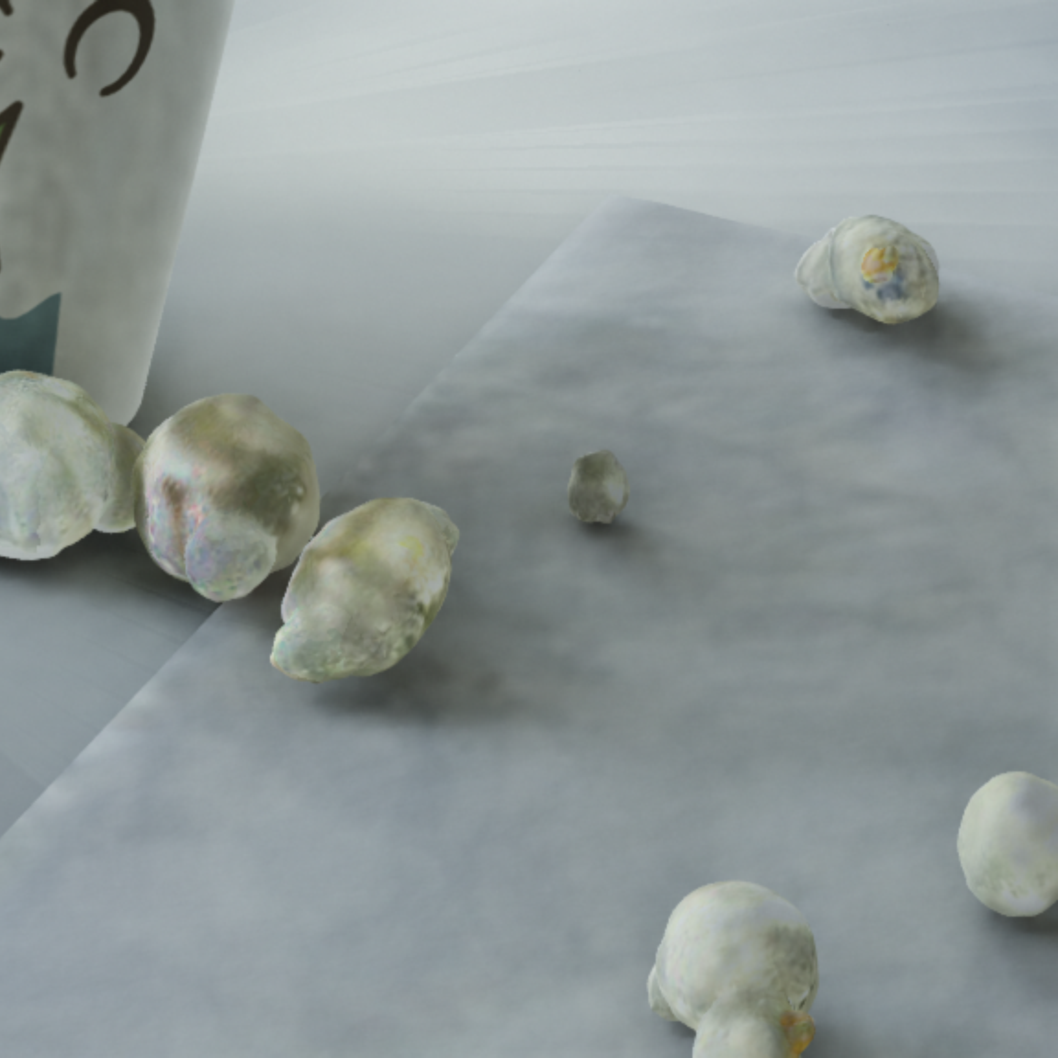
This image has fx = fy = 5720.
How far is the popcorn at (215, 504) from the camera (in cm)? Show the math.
True size ≈ 2.0 cm
Opposite edges: (163, 569), (284, 422)
Apparent size = √((284 - 163)² + (569 - 422)²) = 190 px
Distance from the camera = focal length · true size / apparent size = 5720 · 2.0 / 190 = 60.2 cm
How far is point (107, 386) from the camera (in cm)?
62.8
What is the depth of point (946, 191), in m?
0.73
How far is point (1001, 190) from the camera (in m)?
0.73
